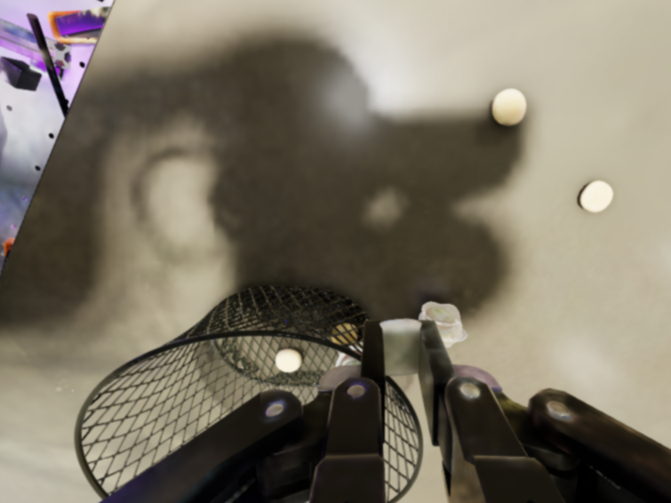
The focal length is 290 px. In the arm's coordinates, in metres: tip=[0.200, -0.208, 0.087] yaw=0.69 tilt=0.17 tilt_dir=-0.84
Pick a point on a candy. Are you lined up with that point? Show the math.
Candy: at (507, 101)
Spot straight below the gripper: (386, 237)
Error right in the picture ≈ 0.078 m
Error up in the picture ≈ 0.101 m
Picture right, in the arm's axes = (cos(yaw), sin(yaw)) = (cos(0.69), sin(0.69)) = (0.771, 0.637)
Picture up, in the arm's axes = (-sin(yaw), cos(yaw)) = (-0.637, 0.771)
Move = error right × picture right + error up × picture up = 0.078 × (0.771, 0.637) + 0.101 × (-0.637, 0.771) = (-0.004, 0.128) m
Target = tip + move = (0.200, -0.208) + (-0.004, 0.128) = (0.196, -0.080) m
Distance to move = √((-0.004)² + 0.128²) = 0.128 m
Lined up (within 0.02 m)? 0.128 ≥ 0.02, so no
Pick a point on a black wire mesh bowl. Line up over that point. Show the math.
Black wire mesh bowl: at (235, 332)
Spot straight below the gripper: (386, 237)
Error right in the picture ≈ -0.078 m
Error up in the picture ≈ -0.011 m
Picture right, in the arm's axes = (cos(yaw), sin(yaw)) = (cos(0.69), sin(0.69)) = (0.771, 0.637)
Picture up, in the arm's axes = (-sin(yaw), cos(yaw)) = (-0.637, 0.771)
Move = error right × picture right + error up × picture up = -0.078 × (0.771, 0.637) + (-0.011) × (-0.637, 0.771) = (-0.053, -0.058) m
Target = tip + move = (0.200, -0.208) + (-0.053, -0.058) = (0.147, -0.266) m
Distance to move = √((-0.053)² + (-0.058)²) = 0.079 m
Lined up already (within 0.02 m)? 0.079 ≥ 0.02, so no
